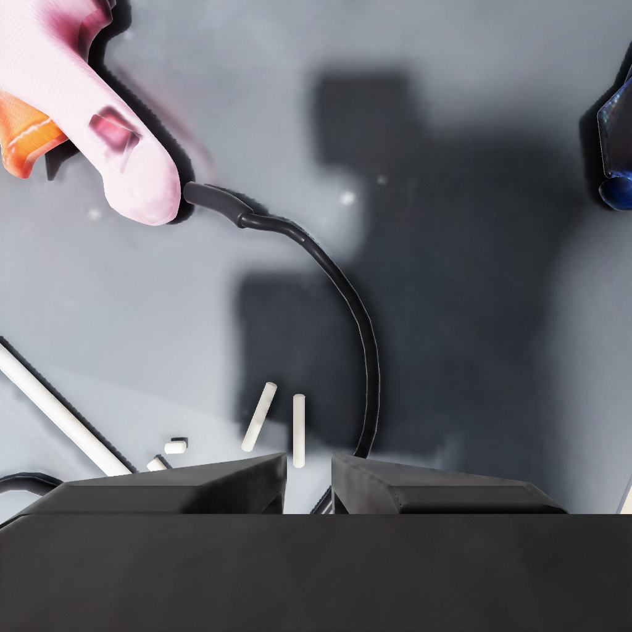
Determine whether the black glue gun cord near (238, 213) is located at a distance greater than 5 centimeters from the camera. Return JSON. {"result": true}
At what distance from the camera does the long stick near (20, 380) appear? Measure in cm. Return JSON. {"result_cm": 12}
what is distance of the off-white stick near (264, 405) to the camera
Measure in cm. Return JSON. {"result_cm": 12}
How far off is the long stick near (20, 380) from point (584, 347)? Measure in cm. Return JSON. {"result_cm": 23}
